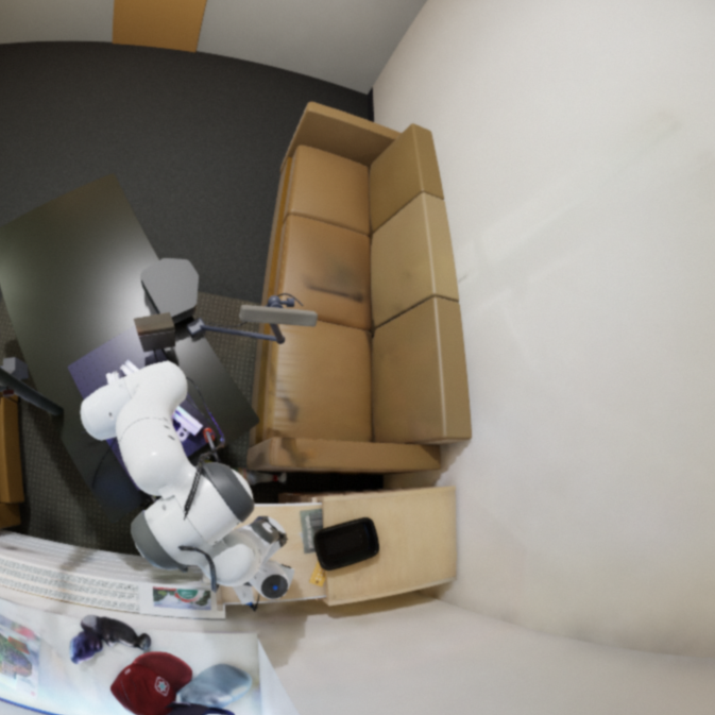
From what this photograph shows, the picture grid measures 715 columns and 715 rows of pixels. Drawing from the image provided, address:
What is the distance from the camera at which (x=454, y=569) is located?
4.390 ft

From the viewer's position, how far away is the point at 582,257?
3.353ft

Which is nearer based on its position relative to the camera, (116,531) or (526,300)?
(526,300)

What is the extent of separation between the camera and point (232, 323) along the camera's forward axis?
204.7cm

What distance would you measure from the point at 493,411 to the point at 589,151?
3.215ft

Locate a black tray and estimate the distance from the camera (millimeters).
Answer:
(336, 542), 1202 millimeters

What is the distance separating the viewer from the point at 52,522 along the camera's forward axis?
1340 millimetres

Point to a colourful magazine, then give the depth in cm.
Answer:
(29, 634), 64.0 cm

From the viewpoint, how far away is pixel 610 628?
0.696m

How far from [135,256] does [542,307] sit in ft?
4.710

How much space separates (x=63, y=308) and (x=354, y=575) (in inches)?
53.56

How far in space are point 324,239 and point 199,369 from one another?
102.1 centimetres

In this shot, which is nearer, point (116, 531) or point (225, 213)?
point (116, 531)

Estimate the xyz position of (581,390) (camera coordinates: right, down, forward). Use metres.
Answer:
(0.652, 0.099, 0.988)

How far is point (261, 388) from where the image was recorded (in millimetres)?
1707

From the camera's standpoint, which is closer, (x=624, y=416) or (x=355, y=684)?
(x=355, y=684)

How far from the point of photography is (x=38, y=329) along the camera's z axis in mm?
982

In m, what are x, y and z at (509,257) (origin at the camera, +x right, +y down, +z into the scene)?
(0.574, -0.374, 1.342)

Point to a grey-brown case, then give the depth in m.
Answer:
(158, 335), 0.978 m

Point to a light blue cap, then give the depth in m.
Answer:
[203, 687], 0.791 m

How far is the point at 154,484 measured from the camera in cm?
50.7

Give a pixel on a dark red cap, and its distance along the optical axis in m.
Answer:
(148, 675), 0.740 m
